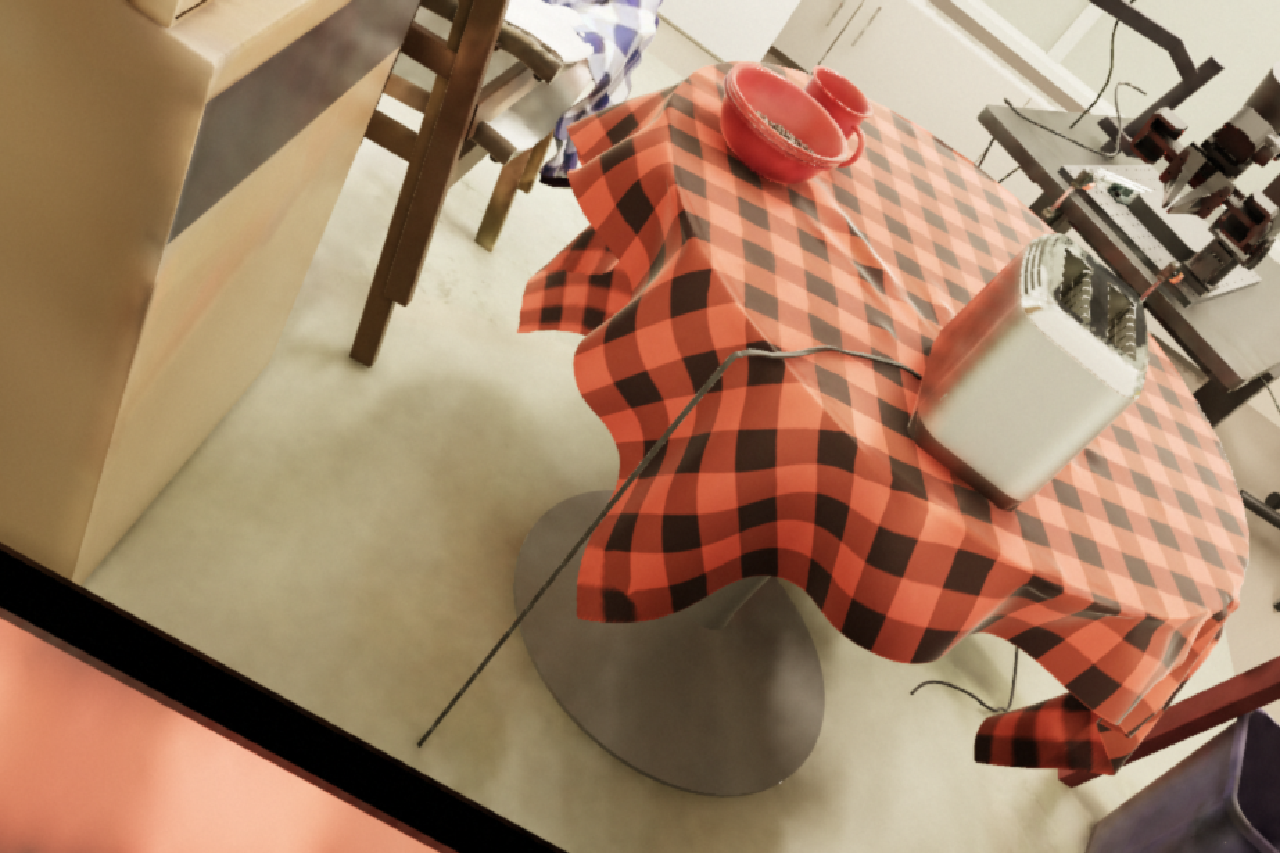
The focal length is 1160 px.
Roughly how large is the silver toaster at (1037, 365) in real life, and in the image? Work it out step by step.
Actual span ~ 27.2 cm
Endpoints: (940, 463), (1122, 281)
Span in pixels = sqrt((1122 - 940)**2 + (463 - 281)**2) = 257 px
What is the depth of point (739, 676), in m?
1.85
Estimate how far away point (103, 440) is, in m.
1.18
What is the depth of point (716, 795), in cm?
174.1
